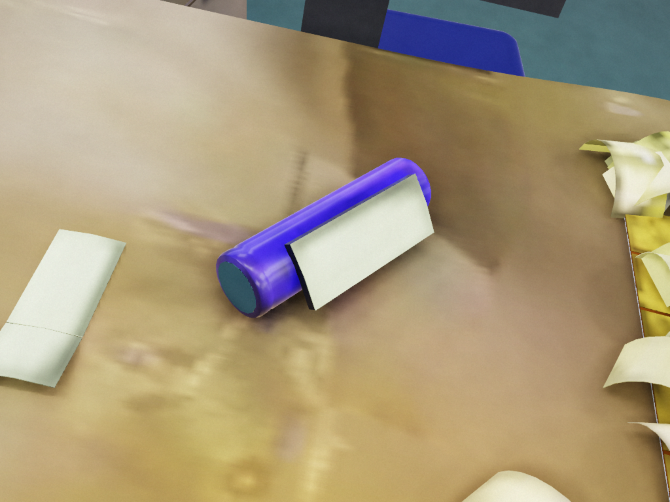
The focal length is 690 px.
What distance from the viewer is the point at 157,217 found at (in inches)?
7.79

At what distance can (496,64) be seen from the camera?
3.109ft

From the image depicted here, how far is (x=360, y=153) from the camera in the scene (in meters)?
0.233

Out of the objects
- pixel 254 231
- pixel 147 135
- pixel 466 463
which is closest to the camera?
pixel 466 463

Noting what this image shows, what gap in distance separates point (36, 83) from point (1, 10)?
48 mm

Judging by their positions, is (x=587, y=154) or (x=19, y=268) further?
(x=587, y=154)

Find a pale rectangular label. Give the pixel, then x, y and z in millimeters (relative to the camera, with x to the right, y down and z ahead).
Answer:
(334, 255), at (0, 1, 178)

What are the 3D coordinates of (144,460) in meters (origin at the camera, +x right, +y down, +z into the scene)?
(-0.041, 0.045, 0.149)

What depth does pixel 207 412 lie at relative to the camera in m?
0.159

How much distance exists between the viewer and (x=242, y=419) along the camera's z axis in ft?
0.524

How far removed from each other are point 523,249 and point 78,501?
0.143 metres

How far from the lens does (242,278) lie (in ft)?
0.553

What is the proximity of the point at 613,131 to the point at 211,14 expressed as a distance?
0.166 meters

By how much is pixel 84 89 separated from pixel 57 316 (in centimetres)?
9.5

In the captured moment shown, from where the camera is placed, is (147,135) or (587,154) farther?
(587,154)

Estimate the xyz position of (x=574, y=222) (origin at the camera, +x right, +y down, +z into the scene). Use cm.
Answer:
(7.9, -0.9, 22.8)

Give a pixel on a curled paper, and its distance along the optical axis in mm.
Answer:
[647, 365], 178 mm

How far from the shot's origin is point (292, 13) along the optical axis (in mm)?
1844

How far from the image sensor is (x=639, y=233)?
226mm
